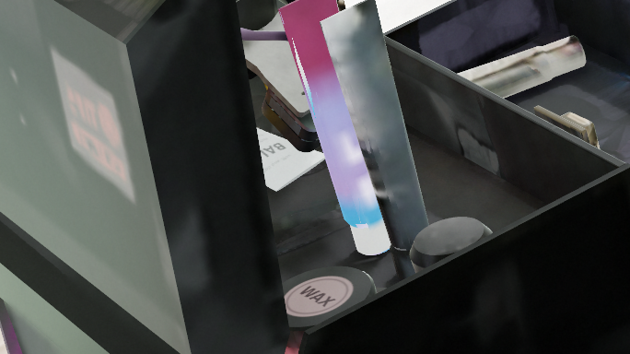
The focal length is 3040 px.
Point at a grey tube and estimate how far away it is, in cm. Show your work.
Position in the image: (395, 198)
Edges: (355, 133), (404, 121)
Size in pixels = √((404 − 355)² + (133 − 121)²) = 50 px
Actual size ≈ 2.8 cm
Depth = focal length × actual size / size in pixels = 3040 × 2.8 / 50 = 170.2 cm
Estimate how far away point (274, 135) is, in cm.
186.5
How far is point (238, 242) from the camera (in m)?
1.514
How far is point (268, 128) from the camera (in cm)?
189.7
